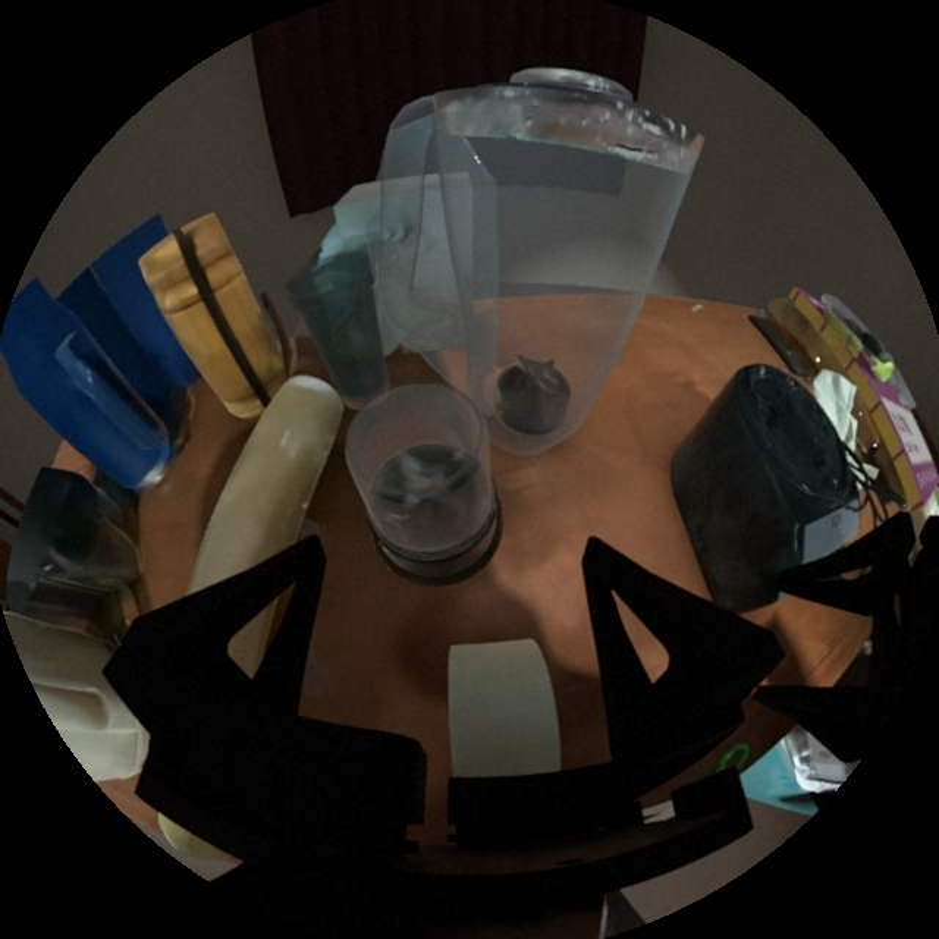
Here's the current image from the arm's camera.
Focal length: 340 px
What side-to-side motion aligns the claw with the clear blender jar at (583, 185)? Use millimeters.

Right: 52 millimeters.

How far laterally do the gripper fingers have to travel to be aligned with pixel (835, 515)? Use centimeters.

Right: 26.6 centimeters.

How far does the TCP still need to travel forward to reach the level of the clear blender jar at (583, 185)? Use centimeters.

5.1 centimeters.

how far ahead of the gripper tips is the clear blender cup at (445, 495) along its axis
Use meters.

0.030 meters.

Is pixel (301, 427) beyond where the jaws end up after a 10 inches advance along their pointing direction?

No.

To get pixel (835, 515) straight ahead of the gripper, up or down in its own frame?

Down.

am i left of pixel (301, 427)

No.

